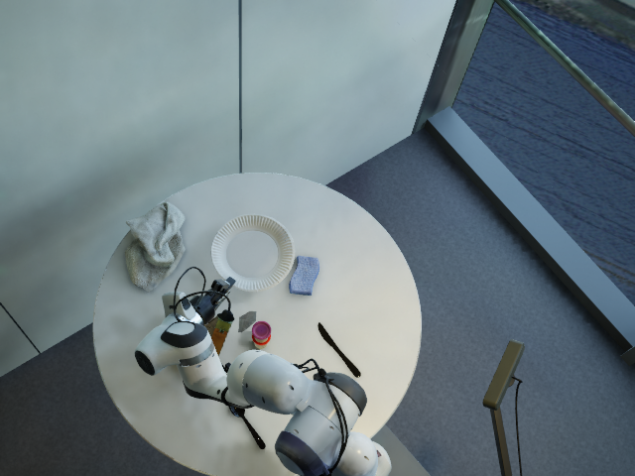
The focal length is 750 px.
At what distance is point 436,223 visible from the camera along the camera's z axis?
353.9 centimetres

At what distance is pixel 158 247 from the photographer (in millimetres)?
2093

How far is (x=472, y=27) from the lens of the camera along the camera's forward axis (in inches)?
125.81

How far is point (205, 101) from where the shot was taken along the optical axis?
2.394 metres

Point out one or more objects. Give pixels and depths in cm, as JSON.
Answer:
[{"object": "blue sponge", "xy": [302, 284], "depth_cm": 213.8}, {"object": "cloth", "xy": [162, 228], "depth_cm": 214.5}, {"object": "plate", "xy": [234, 252], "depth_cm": 202.8}]

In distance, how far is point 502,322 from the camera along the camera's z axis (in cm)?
334.6

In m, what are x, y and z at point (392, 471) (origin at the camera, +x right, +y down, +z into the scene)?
(0.214, 0.667, 2.151)

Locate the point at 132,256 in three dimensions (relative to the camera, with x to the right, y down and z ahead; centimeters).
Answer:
(-51.6, 5.1, 210.3)

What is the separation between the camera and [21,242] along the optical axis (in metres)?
2.377

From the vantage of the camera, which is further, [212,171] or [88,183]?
[212,171]

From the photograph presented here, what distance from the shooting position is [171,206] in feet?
7.135

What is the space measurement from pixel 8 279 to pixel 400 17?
1.644m

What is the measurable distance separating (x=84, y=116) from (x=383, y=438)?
4.094 ft

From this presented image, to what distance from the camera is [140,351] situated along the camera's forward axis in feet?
5.601

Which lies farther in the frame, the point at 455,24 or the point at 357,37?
the point at 455,24

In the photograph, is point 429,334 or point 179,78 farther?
point 429,334

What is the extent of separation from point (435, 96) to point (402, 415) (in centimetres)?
147.7

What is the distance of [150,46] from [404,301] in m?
0.997
